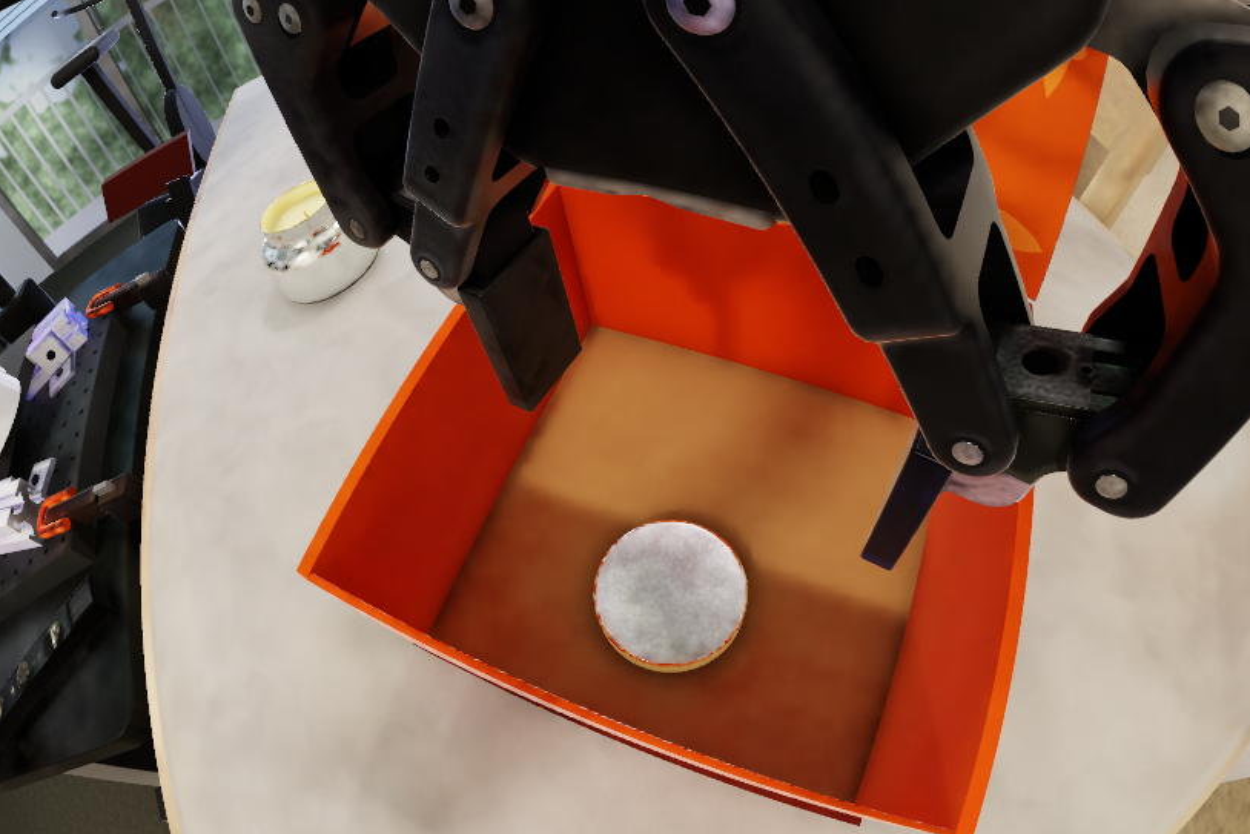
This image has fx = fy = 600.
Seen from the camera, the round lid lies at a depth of 23.9 centimetres.
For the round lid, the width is 6.3 centimetres.
